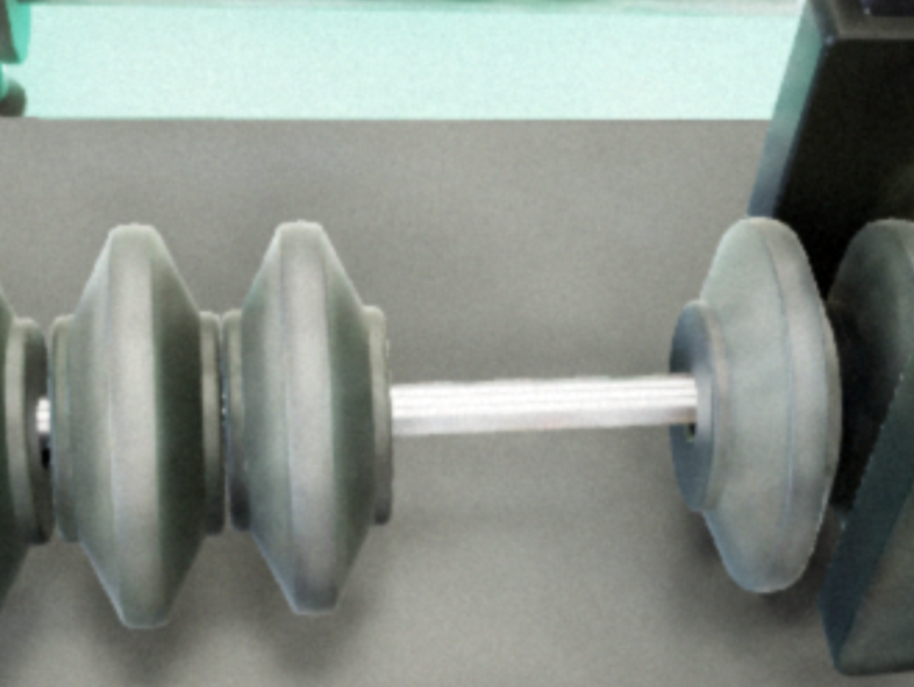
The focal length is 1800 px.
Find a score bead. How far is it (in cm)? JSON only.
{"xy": [145, 485], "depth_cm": 12.8}
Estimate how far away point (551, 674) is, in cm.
15.7
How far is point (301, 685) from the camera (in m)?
0.152
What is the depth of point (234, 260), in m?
0.179
